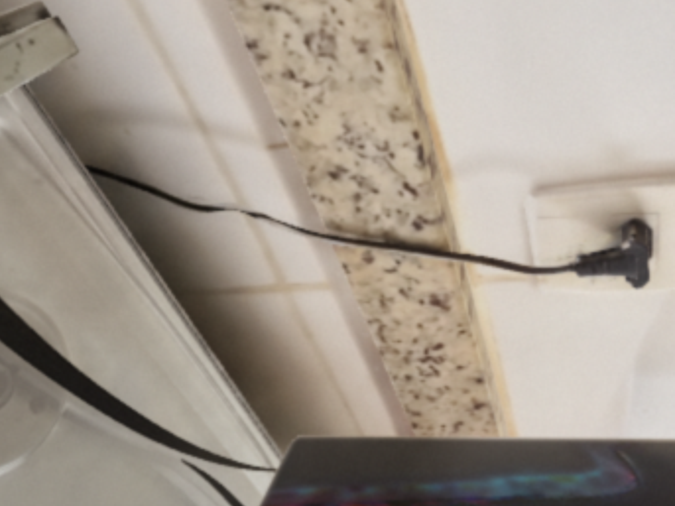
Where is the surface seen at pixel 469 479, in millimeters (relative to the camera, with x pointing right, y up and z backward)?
(35, -60, -140)

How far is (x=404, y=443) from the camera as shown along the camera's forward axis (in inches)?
6.37

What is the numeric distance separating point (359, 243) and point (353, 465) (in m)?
0.25

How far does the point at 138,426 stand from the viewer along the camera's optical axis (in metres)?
0.34

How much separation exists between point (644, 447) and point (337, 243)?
0.27 metres

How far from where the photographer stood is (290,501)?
0.14 metres

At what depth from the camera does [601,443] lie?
0.15m

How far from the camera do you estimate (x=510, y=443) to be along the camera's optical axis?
6.19 inches

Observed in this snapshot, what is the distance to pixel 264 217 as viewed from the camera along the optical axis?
1.322 ft

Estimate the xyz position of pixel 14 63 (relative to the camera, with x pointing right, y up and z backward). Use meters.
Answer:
(-0.147, 0.085, -0.292)

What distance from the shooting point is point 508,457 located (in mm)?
149

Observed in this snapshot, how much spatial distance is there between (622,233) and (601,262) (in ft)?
0.07

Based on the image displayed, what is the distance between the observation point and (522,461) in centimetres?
14.7

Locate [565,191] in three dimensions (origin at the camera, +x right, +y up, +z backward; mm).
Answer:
(143, 36, -338)

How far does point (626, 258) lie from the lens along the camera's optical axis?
1.050 ft
